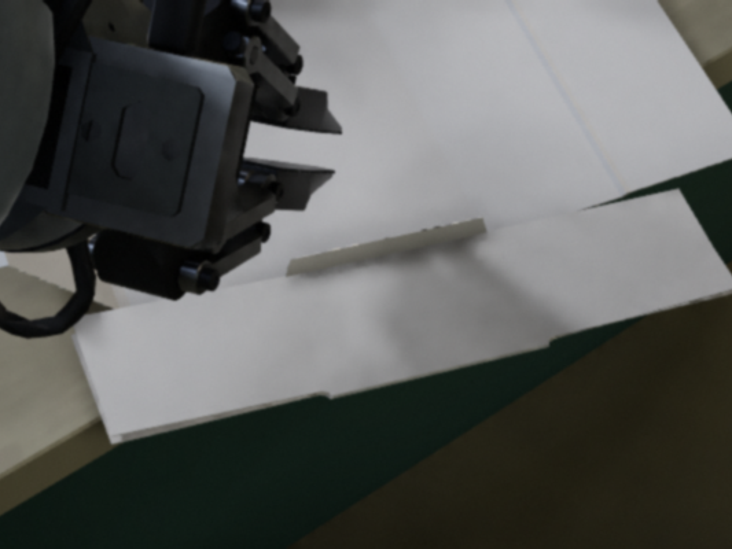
### depth from camera for the point at (100, 195)
Options: 865 mm | 294 mm | 504 mm | 171 mm
504 mm

### Relative to the camera, is the point at (500, 34) nearer than the point at (669, 478)?
Options: Yes | No
Yes

### Compared with the point at (694, 258), is the point at (147, 188) farther from the camera?
Options: Yes | No
No

### depth from camera for the point at (547, 25)
Options: 440 mm | 1620 mm | 229 mm | 844 mm
844 mm

### How far is the point at (604, 139) from where the picture was taken?
Options: 1586 mm | 805 mm
805 mm

### What is the true 3D distance from the point at (100, 195) to the point at (694, 258)?
Options: 318 mm | 217 mm | 468 mm
318 mm

### Estimate the true distance between the point at (500, 34) and the point at (147, 188).
Options: 363 mm | 1207 mm | 2201 mm | 662 mm
363 mm

### Quick check: how far is the point at (604, 139) from the point at (669, 478)?
Options: 2159 mm | 496 mm | 1035 mm
1035 mm

